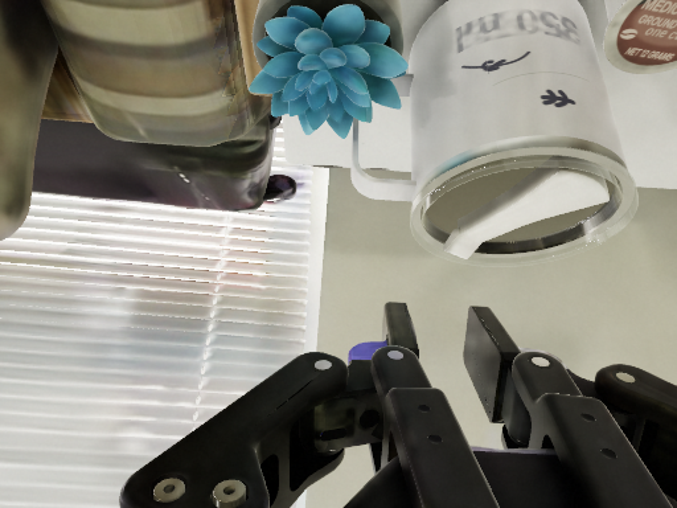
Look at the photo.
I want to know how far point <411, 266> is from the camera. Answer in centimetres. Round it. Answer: 75
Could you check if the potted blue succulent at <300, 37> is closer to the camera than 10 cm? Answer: no
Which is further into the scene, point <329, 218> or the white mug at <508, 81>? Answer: point <329, 218>
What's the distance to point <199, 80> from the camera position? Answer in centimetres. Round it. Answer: 35
